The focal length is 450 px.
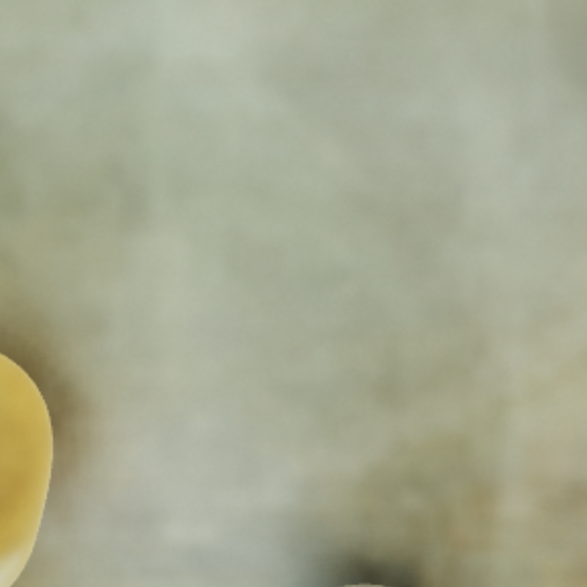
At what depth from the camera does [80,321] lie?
0.104m

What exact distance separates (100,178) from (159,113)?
0.017m

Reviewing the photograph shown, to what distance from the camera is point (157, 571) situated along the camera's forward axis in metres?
0.108

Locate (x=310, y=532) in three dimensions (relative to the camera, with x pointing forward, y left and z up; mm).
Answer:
(101, -4, -59)

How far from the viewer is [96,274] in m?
0.102

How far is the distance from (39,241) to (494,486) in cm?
11.0

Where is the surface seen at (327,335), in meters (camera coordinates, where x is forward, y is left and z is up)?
(0.095, -0.008, -0.010)

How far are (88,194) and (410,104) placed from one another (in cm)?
6.4

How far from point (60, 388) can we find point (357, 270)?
0.070 metres

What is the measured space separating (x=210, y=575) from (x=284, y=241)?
8.4 centimetres

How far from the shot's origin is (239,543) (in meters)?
0.104

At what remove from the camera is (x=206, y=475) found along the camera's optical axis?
10.3 centimetres

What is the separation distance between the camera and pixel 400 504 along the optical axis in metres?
0.096

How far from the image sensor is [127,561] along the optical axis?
10.9cm

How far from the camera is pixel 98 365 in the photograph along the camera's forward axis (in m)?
0.105

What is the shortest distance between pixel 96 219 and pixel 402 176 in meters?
0.060

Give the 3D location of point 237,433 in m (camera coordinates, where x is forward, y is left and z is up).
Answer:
(0.101, 0.012, -0.033)

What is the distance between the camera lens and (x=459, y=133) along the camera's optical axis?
88 millimetres
